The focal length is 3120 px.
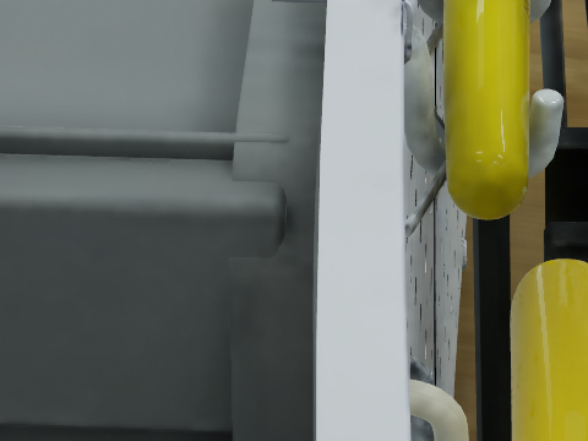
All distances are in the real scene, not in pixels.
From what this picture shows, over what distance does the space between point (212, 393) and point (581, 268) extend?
60 mm

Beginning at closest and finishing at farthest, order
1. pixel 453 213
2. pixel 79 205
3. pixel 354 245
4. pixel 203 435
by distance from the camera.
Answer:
pixel 354 245
pixel 79 205
pixel 203 435
pixel 453 213

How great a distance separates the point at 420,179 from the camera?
695mm

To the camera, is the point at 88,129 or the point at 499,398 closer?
the point at 88,129

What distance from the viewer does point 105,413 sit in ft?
1.53

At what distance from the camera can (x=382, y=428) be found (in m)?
0.38

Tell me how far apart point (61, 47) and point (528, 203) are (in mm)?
664

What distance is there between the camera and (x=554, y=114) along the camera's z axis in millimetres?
533

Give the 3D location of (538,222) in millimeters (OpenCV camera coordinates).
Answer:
(89, 1, 1139)

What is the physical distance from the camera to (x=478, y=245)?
0.59 meters

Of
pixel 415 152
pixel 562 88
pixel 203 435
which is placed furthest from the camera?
pixel 562 88

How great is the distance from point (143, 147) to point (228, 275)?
0.02 m

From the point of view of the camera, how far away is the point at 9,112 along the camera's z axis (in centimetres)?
48.0

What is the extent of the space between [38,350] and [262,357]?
0.109ft

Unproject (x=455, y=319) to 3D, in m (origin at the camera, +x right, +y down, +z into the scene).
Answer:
(0.054, 0.033, 1.055)

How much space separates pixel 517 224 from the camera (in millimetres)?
1137

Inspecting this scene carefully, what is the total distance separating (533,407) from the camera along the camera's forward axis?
1.430 feet

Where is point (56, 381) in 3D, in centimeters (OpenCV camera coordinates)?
(-3.5, 2.4, 46.4)

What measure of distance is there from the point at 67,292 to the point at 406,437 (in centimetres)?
9.2

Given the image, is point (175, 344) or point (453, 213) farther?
point (453, 213)

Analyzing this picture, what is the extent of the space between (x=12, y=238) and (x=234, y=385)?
0.04m

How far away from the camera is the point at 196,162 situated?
45.3 cm
